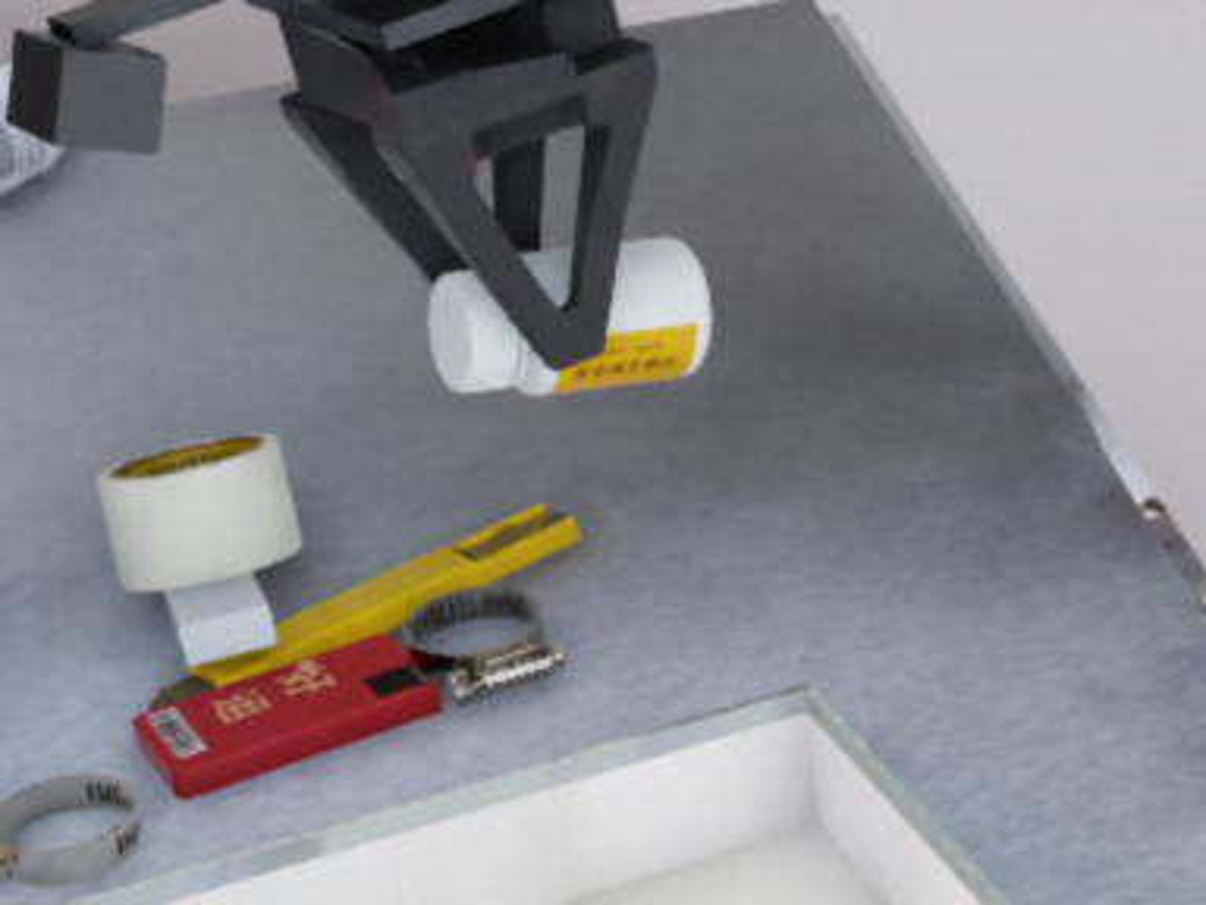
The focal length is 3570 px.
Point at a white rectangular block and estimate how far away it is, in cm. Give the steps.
Pixel: (202, 620)
Edges: (173, 629), (266, 606)
Span in the image = sqrt((266 - 173)**2 + (629 - 606)**2) = 96 px
Real span ~ 2.4 cm
Depth = focal length * real span / span in the image = 3570 * 2.4 / 96 = 89.2 cm
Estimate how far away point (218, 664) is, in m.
0.90
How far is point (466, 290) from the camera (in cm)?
86.5
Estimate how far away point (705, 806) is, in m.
0.80
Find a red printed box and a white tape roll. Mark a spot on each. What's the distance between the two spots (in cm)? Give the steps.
Red printed box: pixel (224, 721), depth ~ 87.2 cm
White tape roll: pixel (149, 504), depth ~ 92.5 cm
Difference across the image ~ 5.9 cm
Depth difference = 92.5 - 87.2 = 5.3 cm
Distance = sqrt(difference across the image**2 + depth difference**2) = sqrt(5.9**2 + 5.3**2) = 7.9 cm
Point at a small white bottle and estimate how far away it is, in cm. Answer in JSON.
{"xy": [648, 325], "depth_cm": 87.9}
